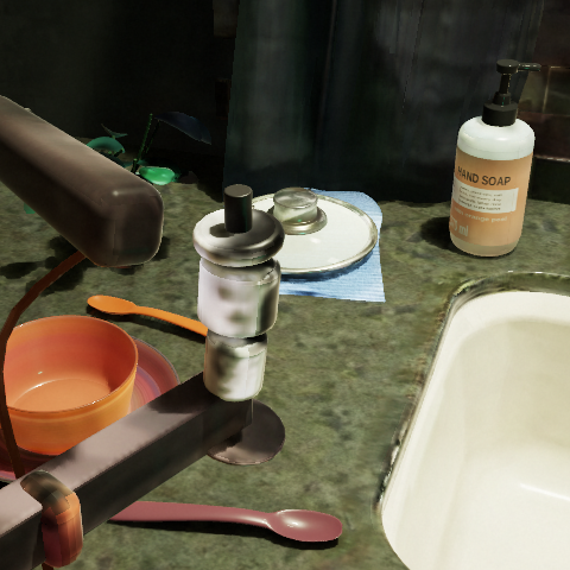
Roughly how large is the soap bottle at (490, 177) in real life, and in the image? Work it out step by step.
Actual size ~ 12.6 cm
Edges: (481, 256), (497, 127)
Size in pixels = sqrt((497 - 481)**2 + (256 - 127)**2) = 130 px
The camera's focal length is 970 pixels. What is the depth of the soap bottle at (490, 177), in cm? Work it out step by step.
Depth = focal length * actual size / size in pixels = 970 * 12.6 / 130 = 94.0 cm
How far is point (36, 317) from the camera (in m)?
0.876
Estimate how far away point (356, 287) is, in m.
0.888
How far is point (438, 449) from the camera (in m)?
0.822
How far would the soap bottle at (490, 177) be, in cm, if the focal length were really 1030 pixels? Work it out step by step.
Depth = focal length * actual size / size in pixels = 1030 * 12.6 / 130 = 99.8 cm
